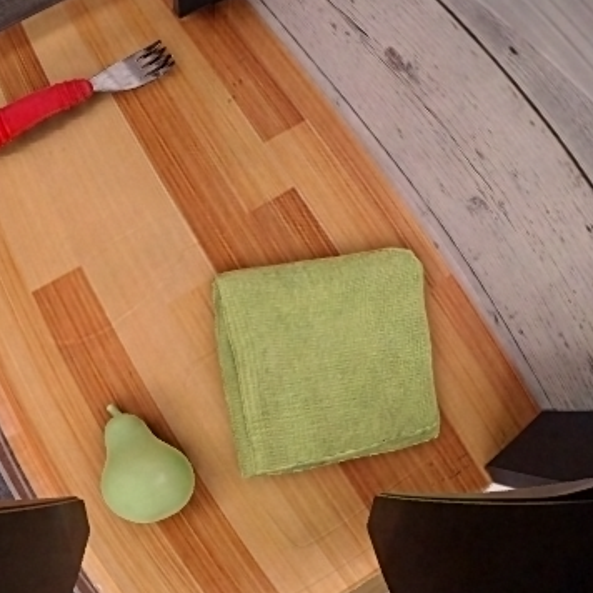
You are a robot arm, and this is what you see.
Depth of the surface at [418, 363] from the viewer, in mm? Reply in plain English.
Around 251mm.

Between the green pear at [147, 475] and the red handled fork at [127, 79], which is nearer the lens? Reply in plain English.
The green pear is the nearer one.

What is the true 3D distance from the green pear at [147, 475] to the red handled fork at [127, 79], in mm? Reply in plain English.
217mm

Say whether the green cloth at [323, 397] is located less than 400mm from the camera that shot this. Answer yes or no.
Yes

Give the depth of the surface at [72, 367] relative to the camera. Report lengths in mm. Reply in plain English.
It's about 232mm away.

